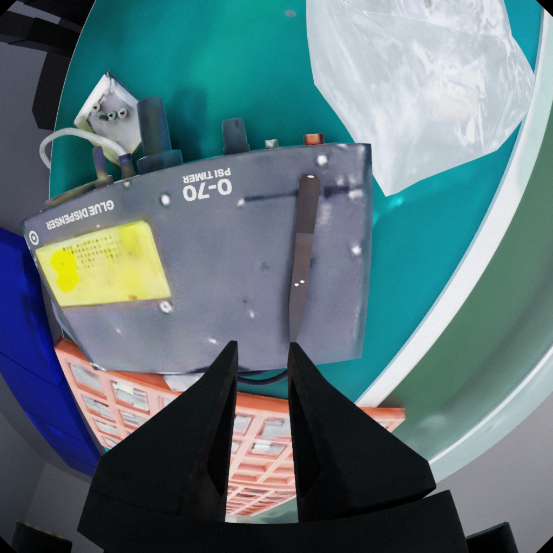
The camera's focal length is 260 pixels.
Input: Looking at this photo, what's the depth of the clear hose at pixel x=55, y=135? Answer in millimeters.
Output: 136 millimetres
Input: At what distance from the camera does the tweezers at pixel x=304, y=226 appear? Answer in millimeters.
Output: 130 millimetres
Input: the depth at the large clear plastic bag at pixel x=405, y=116? Answer in millimeters.
Output: 123 millimetres
Input: How far away does the surface at x=44, y=337 sit from the point where this was shot? Answer in millimeters.
Output: 1192 millimetres
Input: How far does the dispenser control box at pixel x=151, y=269 lie from the point of view of this shot? Answer in millimeters.
Output: 143 millimetres
Input: distance the dispenser control box at pixel x=151, y=269 and the large clear plastic bag at pixel x=405, y=116
Answer in millimeters.
Output: 178 millimetres
Input: Could you estimate how much farther the surface at x=466, y=398 is from the camera than the surface at x=133, y=288? Answer in millimeters.
Output: 200 millimetres
